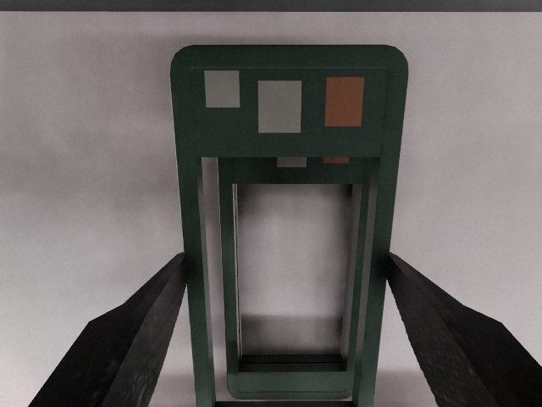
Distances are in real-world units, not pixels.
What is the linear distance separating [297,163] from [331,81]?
0.04 m

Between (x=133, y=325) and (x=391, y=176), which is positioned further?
(x=391, y=176)

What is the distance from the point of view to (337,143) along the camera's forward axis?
0.08m

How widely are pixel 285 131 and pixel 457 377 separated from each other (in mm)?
77

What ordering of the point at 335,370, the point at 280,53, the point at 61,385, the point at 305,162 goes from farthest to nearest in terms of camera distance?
the point at 335,370, the point at 305,162, the point at 280,53, the point at 61,385

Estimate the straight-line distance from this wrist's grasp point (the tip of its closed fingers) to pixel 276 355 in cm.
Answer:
9.5

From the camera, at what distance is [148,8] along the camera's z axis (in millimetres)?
113

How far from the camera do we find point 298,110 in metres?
0.08

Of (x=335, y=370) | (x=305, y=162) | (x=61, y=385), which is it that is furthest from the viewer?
(x=335, y=370)

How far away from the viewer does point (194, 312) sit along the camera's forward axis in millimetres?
94

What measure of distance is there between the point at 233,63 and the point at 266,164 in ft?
0.16

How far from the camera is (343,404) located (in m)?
0.11

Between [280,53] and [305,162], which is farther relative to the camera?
[305,162]

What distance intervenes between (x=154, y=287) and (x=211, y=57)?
0.235 ft

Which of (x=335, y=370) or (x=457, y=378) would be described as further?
(x=335, y=370)

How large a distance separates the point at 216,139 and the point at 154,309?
5.4 centimetres

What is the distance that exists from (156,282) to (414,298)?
0.252 feet

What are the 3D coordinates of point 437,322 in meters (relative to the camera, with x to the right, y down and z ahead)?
(0.042, 0.030, 0.060)

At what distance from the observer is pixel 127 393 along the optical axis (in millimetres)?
51

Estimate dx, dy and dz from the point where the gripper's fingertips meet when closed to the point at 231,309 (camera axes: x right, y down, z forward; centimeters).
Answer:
(-2.7, 3.8, 3.3)

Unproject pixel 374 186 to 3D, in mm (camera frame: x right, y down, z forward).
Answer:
(37, -6, 86)

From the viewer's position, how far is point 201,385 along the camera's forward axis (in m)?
0.10

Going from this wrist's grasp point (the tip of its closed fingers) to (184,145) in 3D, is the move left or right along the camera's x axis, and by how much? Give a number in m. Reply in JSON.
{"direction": "left", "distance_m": 0.035}

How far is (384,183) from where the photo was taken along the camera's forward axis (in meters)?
0.08

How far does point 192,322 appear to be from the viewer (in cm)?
9.5

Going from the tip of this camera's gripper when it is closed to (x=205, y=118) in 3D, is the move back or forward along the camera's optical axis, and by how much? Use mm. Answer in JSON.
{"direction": "back", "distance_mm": 18}

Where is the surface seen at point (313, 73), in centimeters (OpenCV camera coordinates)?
(1.4, -4.1, 7.7)
